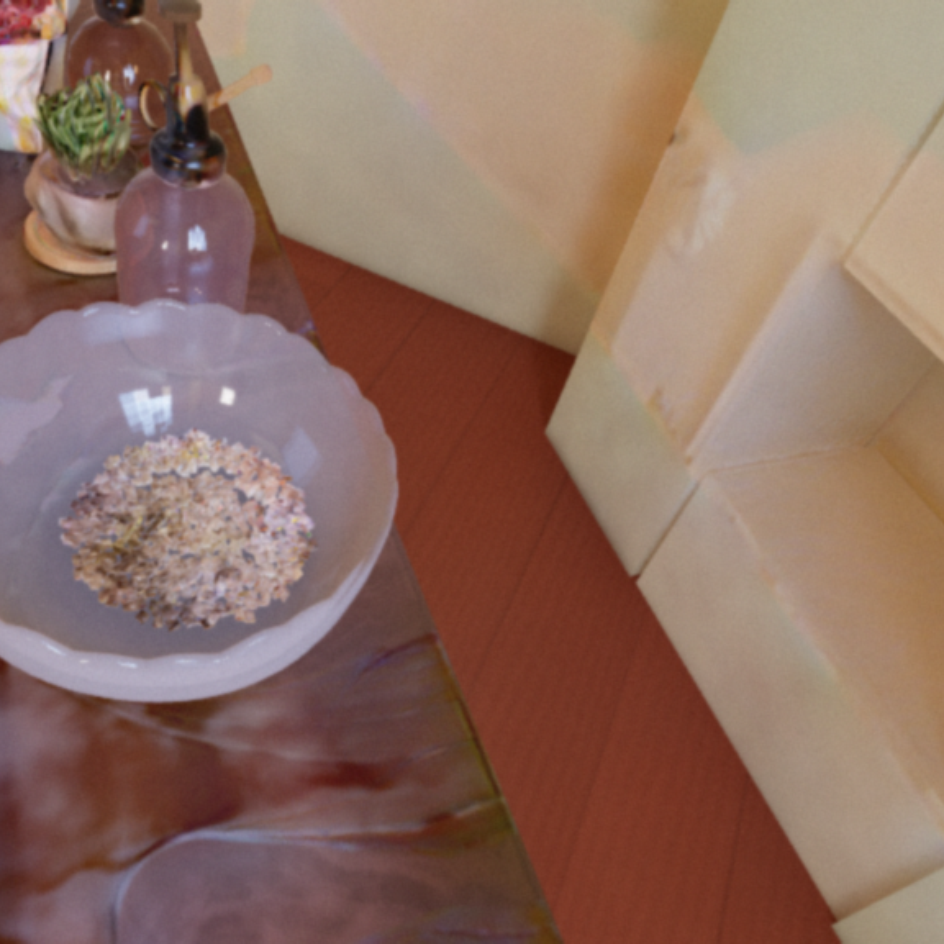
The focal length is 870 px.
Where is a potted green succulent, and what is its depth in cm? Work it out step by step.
Location: (82, 131)
Opposite edges: (74, 250), (97, 72)
Apparent size = √((97 − 74)² + (250 − 72)²) = 179 px
True size ≈ 10.5 cm
Depth = focal length × true size / apparent size = 870 × 10.5 / 179 = 51.0 cm
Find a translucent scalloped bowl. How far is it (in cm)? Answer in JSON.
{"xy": [226, 371], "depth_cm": 44.3}
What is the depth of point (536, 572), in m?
1.348
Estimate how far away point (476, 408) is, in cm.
157.2
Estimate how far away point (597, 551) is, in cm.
139.5
